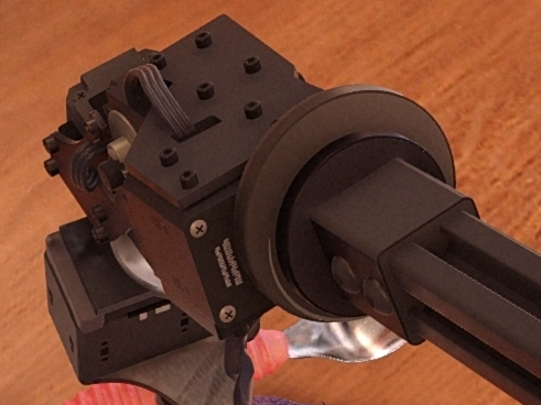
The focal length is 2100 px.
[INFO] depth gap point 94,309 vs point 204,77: 7cm
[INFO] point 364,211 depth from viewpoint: 43cm
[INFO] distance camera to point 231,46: 49cm
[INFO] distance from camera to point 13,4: 79cm
